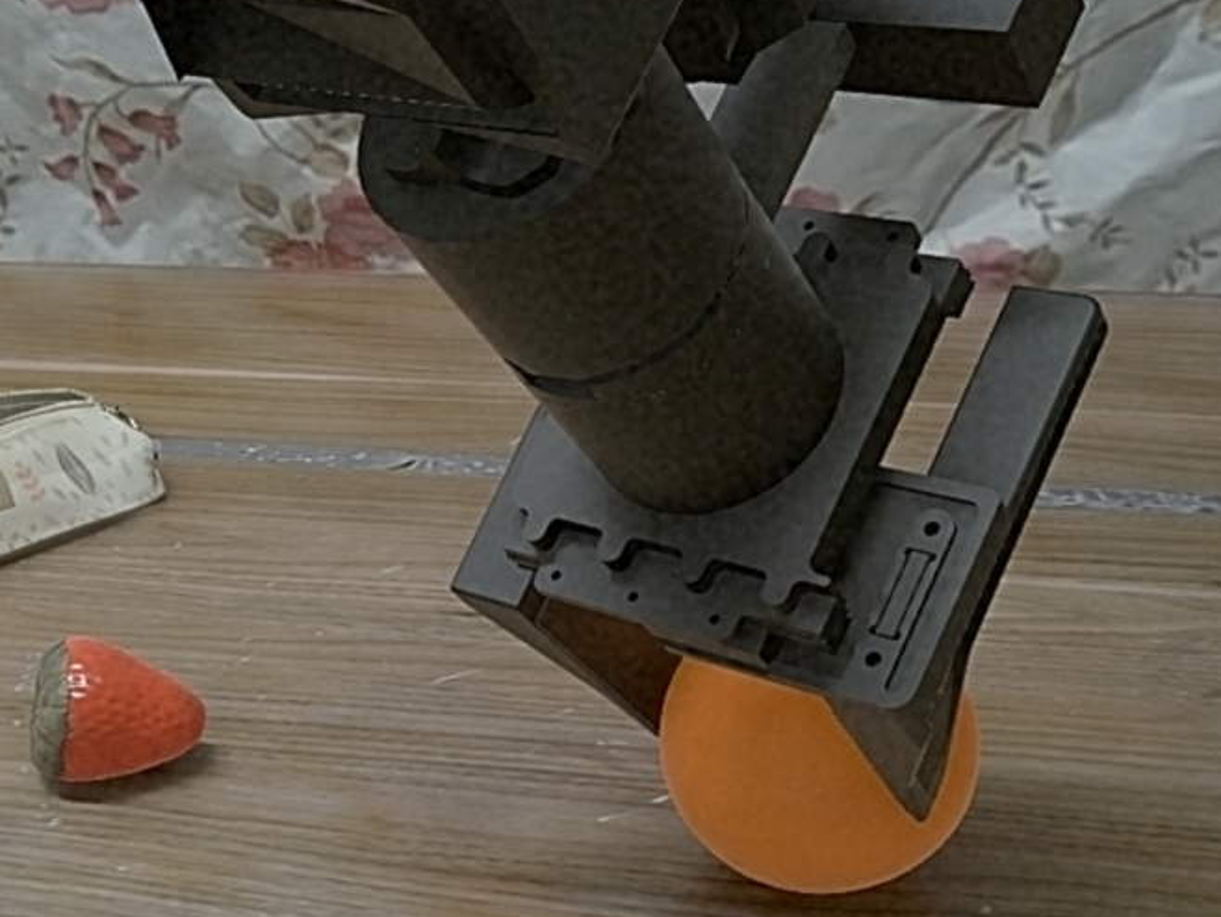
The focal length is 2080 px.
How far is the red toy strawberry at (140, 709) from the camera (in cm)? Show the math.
True size ≈ 4.9 cm
Opposite edges: (32, 709), (203, 709)
Size in the image = 203 - 32 = 171 px
Distance = focal length · true size / size in the image = 2080 · 4.9 / 171 = 59.6 cm
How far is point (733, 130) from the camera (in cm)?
42.8
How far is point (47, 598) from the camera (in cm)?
72.0
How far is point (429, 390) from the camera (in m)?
0.90
